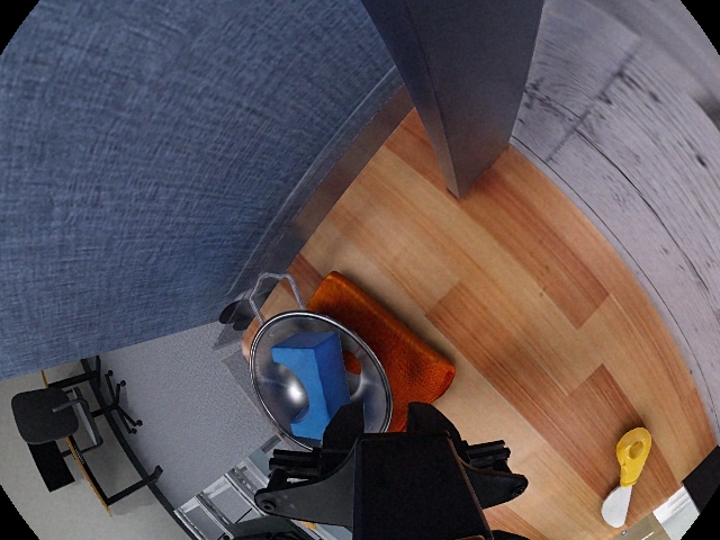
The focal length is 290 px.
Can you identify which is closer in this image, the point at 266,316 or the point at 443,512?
the point at 443,512

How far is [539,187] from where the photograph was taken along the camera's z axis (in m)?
0.135

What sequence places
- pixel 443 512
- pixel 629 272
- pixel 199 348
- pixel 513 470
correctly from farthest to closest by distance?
pixel 199 348 → pixel 513 470 → pixel 629 272 → pixel 443 512

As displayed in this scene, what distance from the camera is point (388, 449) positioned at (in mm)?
68

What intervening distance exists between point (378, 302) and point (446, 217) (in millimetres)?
65

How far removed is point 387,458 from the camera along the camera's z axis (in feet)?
0.210

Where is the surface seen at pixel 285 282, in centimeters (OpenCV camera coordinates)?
(-5.4, 0.9, 20.4)

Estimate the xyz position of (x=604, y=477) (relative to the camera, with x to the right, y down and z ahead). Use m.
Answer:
(0.183, 0.155, 0.119)

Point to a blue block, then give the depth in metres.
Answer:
(325, 375), 0.147 metres

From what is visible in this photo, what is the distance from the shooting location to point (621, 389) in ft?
0.388

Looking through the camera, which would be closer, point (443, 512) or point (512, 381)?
point (443, 512)

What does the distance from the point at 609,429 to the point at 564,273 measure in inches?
4.65

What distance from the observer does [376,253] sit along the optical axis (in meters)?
0.175

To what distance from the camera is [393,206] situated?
0.169 metres

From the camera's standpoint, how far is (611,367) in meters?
0.122

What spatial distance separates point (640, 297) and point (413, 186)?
0.158m

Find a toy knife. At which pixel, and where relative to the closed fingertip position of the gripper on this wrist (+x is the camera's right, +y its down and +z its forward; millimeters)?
(635,446), offset (171, 39, -37)

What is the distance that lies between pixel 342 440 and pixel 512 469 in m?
0.145

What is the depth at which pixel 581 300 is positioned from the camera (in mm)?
130
